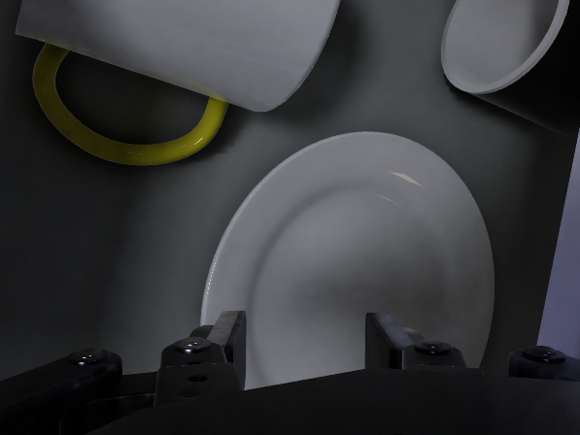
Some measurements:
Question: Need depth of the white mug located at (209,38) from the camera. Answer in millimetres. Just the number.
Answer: 184

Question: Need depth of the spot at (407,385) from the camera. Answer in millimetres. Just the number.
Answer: 21

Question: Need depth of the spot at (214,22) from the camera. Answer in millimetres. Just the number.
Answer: 181

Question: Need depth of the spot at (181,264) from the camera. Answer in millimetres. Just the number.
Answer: 258

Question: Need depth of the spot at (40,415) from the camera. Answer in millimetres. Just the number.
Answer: 84

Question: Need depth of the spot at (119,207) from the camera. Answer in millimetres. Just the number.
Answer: 242

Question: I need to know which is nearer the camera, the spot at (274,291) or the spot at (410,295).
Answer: spot at (274,291)

